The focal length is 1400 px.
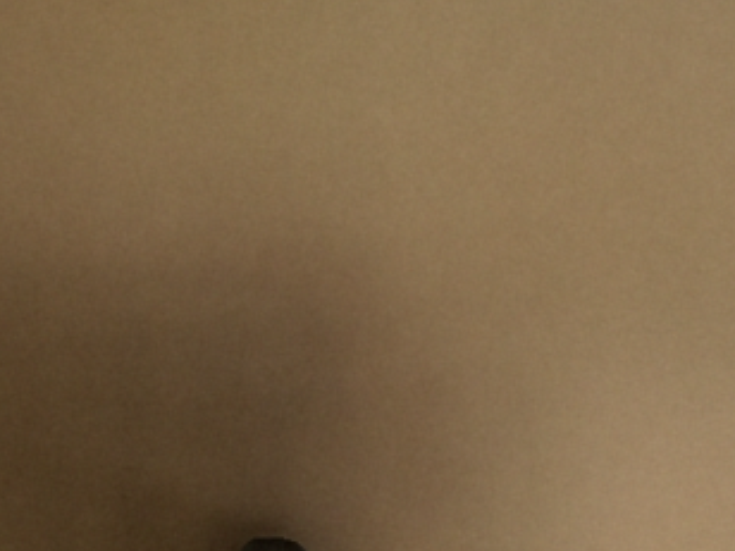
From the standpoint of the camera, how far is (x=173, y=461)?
0.111 m

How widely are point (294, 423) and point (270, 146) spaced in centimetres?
2.2

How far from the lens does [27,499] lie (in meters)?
0.114

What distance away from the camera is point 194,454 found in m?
0.111

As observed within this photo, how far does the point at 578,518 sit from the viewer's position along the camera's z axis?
0.117m

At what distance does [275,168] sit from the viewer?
0.362 ft

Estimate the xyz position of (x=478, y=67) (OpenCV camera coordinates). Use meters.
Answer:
(0.009, -0.017, 0.112)

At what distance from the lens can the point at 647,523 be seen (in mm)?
120

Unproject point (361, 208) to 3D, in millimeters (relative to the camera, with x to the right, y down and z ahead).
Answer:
(-1, -5, 111)

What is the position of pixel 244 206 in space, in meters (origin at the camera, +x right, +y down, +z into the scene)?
(-0.010, -0.005, 0.110)

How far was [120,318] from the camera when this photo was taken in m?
0.111

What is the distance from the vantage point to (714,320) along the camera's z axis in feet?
0.396

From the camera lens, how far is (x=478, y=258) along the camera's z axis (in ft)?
0.369
